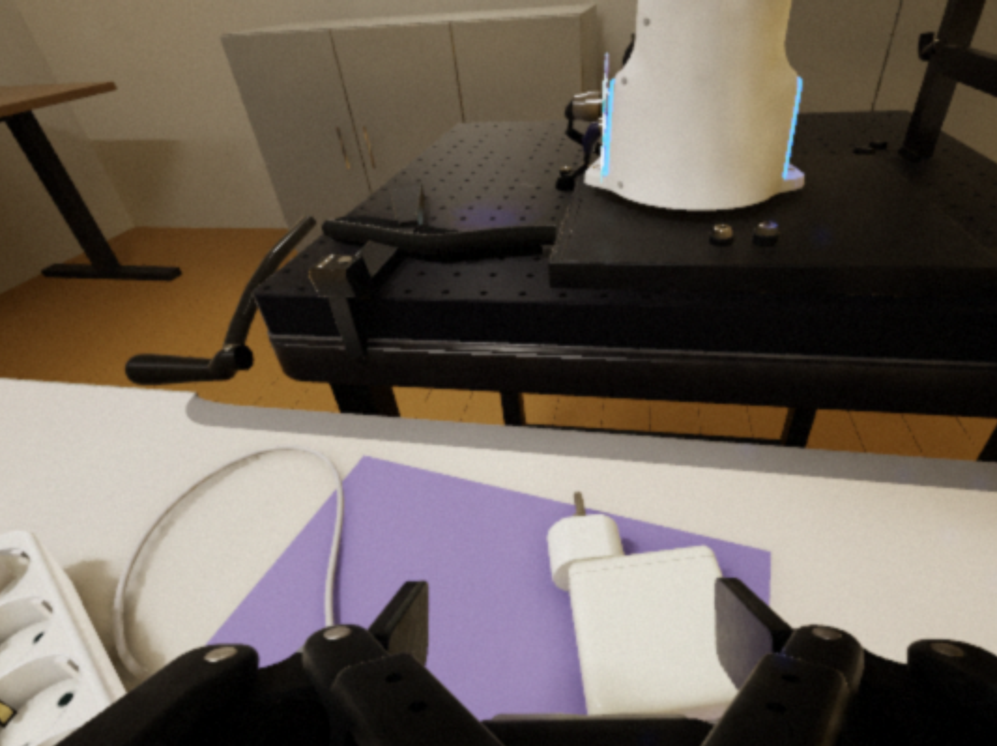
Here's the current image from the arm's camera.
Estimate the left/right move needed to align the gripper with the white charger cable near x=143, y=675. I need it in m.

Left 0.190 m.

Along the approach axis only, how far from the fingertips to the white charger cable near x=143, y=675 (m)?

~0.095 m.

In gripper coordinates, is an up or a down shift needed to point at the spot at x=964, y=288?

Up.

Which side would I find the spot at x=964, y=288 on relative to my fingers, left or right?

Right.

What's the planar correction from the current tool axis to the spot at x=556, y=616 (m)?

Left 0.002 m; down 0.047 m.

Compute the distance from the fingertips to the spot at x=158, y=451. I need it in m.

~0.361 m.

